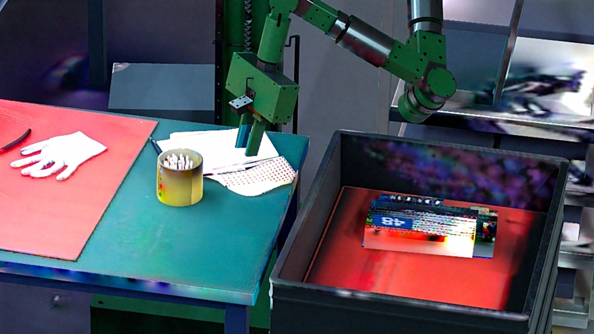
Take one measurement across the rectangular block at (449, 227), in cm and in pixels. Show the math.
Physical span: about 24.4 cm
Opposite edges: (366, 220), (496, 231)
Span in pixels = sqrt((496 - 366)^2 + (231 - 220)^2) = 130 px
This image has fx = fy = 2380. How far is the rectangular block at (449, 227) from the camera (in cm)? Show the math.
Depth = focal length * physical span / span in pixels = 2380 * 24.4 / 130 = 446.7 cm
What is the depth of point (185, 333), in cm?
489.9
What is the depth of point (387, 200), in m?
4.484
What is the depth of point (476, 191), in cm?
452.6
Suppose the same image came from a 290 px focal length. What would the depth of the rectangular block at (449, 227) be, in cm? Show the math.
Depth = focal length * physical span / span in pixels = 290 * 24.4 / 130 = 54.4 cm
